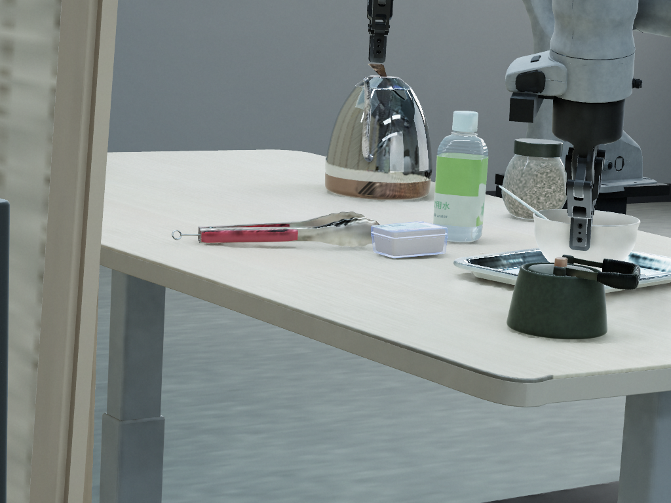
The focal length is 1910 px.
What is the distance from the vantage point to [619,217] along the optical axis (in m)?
2.153

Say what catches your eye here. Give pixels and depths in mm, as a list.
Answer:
- clear bottle [455,149]: 2313 mm
- purple plastic box [394,243]: 2179 mm
- dark pot [573,318]: 1781 mm
- silver kettle [363,132]: 2603 mm

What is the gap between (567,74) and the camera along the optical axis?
1.964 meters

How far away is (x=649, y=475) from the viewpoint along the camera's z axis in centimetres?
195.6

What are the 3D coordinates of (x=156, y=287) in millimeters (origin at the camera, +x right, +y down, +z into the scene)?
(-271, 55, 2887)

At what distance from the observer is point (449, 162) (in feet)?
7.596

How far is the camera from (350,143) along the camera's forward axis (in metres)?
2.662

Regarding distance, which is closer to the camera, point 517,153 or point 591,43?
point 591,43

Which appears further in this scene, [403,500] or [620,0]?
[403,500]

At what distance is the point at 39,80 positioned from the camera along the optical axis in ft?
3.812

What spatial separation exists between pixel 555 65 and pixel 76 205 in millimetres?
952

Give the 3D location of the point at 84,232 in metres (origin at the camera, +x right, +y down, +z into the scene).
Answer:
(-0.146, -0.011, 1.110)

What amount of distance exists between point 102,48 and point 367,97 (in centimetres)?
151.3

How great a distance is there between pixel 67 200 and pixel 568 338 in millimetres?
773

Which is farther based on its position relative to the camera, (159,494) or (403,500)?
(403,500)

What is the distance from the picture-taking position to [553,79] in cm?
197.2

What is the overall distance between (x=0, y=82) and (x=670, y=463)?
0.997 metres

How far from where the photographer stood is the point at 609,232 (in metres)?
2.063
